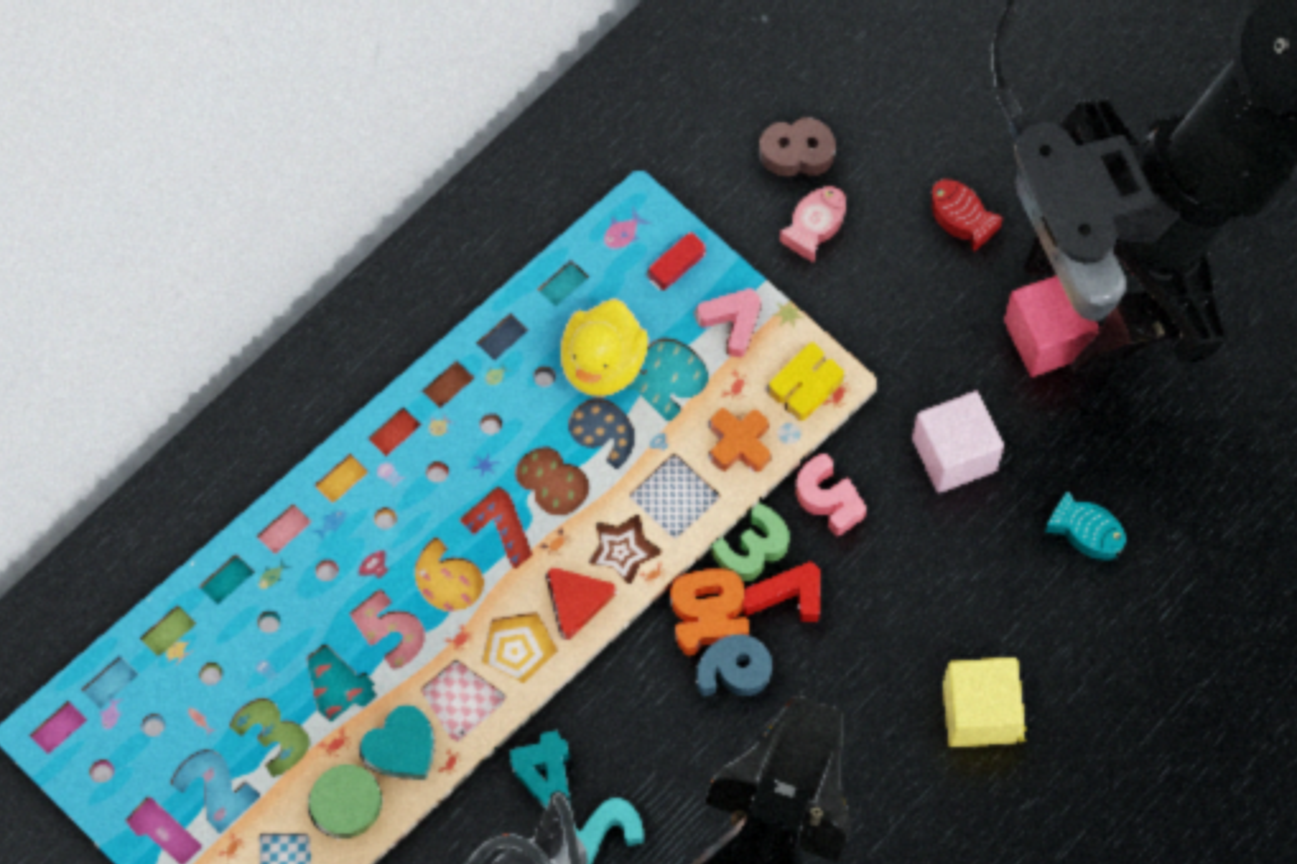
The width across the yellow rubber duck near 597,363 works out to 0.04 m.
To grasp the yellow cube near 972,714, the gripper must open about 0.04 m.
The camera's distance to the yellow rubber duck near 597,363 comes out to 1.25 m.
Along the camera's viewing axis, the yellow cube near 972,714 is 1.21 m out.
